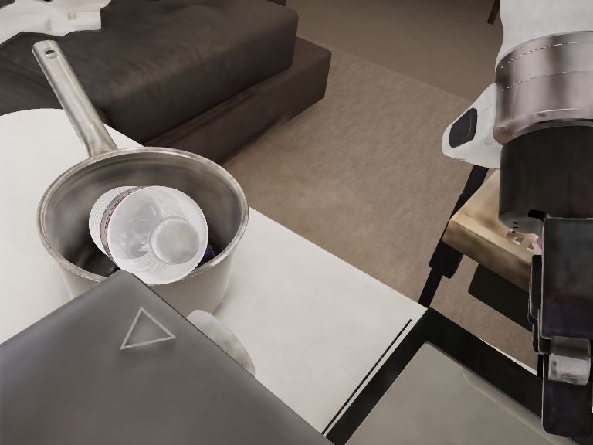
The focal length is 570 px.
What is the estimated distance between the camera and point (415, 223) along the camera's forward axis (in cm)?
173.1

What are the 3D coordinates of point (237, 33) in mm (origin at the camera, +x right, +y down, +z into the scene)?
(-160, -511, 1543)

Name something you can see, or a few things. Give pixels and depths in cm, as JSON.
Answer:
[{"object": "clear water bottle", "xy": [125, 222], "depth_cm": 34.5}]

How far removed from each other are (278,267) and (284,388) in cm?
12.2

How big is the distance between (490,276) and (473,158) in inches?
9.12

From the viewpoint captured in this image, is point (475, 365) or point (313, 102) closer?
point (475, 365)

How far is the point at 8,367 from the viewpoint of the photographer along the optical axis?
185 millimetres

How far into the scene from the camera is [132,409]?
0.18 m

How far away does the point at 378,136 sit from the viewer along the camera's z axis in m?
2.06

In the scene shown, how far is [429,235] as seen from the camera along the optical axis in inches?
66.91

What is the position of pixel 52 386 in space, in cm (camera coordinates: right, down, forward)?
(-7.8, 5.2, 18.2)

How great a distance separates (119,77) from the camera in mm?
1292

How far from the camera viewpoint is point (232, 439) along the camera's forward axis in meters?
0.18

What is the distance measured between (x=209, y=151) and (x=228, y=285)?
119.5cm

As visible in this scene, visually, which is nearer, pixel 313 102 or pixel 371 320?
pixel 371 320

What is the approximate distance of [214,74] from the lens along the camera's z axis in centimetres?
151.8

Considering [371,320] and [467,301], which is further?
[467,301]

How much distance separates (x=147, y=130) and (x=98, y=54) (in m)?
0.21
